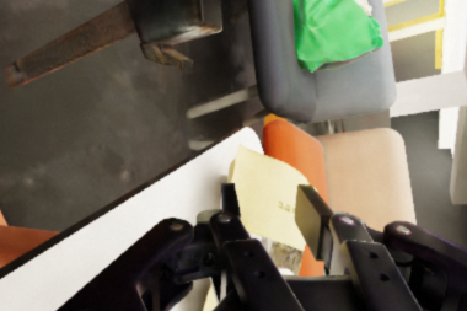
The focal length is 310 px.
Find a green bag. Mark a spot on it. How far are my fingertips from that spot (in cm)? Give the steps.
Where the fingertips would meet: at (264, 199), depth ≈ 16.7 cm
Green bag: at (323, 31), depth ≈ 127.3 cm
Forward = object depth - fingertip depth = 127.3 - 16.7 = 110.6 cm
Right of the fingertips ≈ 44.8 cm
Down from the fingertips ≈ -50.7 cm
Total distance = √(forward² + right² + down²) = √(110.6² + 44.8² + (-50.7)²) = 129.7 cm
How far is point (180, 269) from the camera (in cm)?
11.7
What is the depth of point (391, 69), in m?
1.42
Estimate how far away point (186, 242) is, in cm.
11.0
